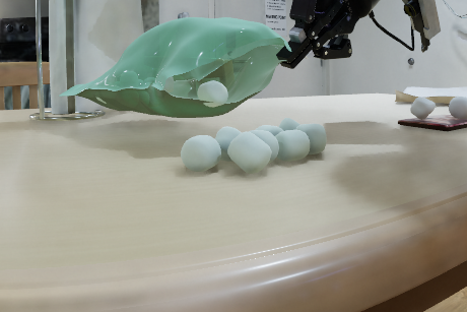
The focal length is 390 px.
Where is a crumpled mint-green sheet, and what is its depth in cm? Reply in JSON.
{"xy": [208, 44], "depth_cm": 35.3}
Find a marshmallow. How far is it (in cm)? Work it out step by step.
Location: (252, 152)
Edges: (234, 139), (264, 165)
Size in pixels = sqrt((264 - 234)^2 + (165 - 139)^2) = 40 px
Physical size: about 2.6 cm
Depth = focal length * physical size / size in pixels = 390 * 2.6 / 40 = 25.4 cm
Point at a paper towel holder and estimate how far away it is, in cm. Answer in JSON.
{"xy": [41, 115], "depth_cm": 54.3}
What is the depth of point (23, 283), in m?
0.107
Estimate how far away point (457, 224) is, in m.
0.153
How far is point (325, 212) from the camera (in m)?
0.169
